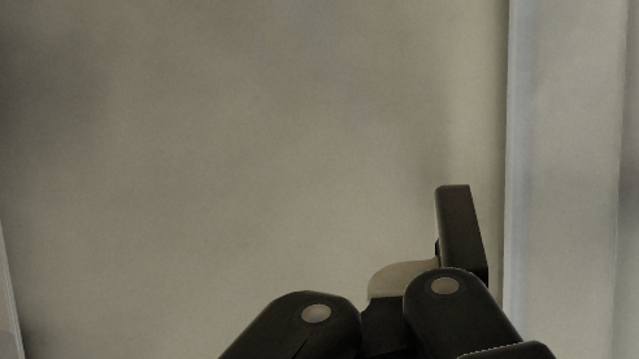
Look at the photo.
alignment offset from the tool axis to the point at (304, 108) (inches; use signs: + is right and down)	-2.1, -0.7
the point at (304, 108) approach depth from fingertips (inches)	0.7
